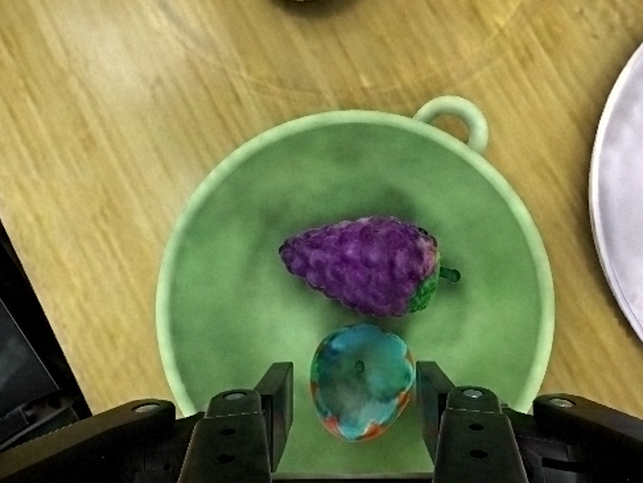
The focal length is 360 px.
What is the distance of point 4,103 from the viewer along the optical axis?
21.9cm

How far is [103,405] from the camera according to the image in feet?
0.67

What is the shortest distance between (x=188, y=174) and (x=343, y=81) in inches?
3.94

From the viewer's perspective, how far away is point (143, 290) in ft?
0.68

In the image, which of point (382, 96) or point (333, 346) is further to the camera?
point (382, 96)

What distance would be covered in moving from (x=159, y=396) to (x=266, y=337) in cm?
6.4

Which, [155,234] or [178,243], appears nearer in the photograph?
[178,243]

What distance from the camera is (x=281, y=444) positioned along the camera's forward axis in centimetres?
10.9

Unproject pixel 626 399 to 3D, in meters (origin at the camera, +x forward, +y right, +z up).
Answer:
(0.178, 0.161, -0.083)

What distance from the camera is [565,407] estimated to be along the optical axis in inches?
2.93

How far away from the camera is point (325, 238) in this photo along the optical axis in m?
0.17

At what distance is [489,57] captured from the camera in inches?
7.63

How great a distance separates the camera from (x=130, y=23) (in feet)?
0.70

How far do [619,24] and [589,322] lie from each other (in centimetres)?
16.8

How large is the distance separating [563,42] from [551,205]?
0.09 m

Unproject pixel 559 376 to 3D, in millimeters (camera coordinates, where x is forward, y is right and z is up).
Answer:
(182, 126, -72)

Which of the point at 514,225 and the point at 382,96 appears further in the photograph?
the point at 382,96

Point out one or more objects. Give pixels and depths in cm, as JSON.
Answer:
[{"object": "purple toy", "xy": [367, 257], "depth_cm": 14.9}, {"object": "toy strawberry", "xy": [346, 379], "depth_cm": 14.1}]
